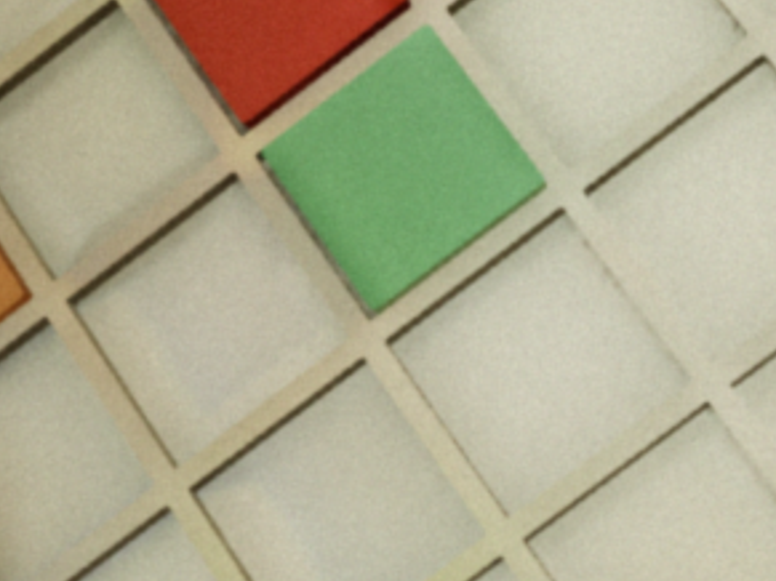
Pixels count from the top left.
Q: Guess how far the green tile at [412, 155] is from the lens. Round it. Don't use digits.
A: twenty-two centimetres
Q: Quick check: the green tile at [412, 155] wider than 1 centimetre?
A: yes
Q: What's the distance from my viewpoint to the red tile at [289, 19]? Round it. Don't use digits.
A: twenty-three centimetres
